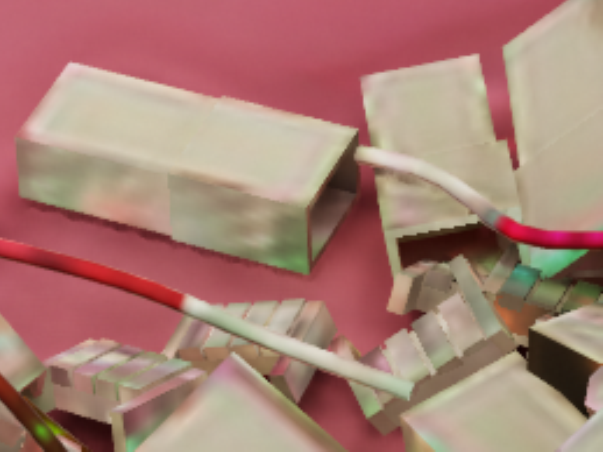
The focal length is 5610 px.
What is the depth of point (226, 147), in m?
0.416
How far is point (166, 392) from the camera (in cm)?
39.2
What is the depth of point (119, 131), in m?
0.419
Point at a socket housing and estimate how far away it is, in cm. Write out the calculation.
Location: (222, 145)
Edge pixels: (23, 124), (353, 207)
Span in pixels = sqrt((353 - 23)^2 + (207 - 124)^2) = 340 px
True span: about 2.5 cm
Distance = focal length * true span / span in pixels = 5610 * 2.5 / 340 = 41.2 cm
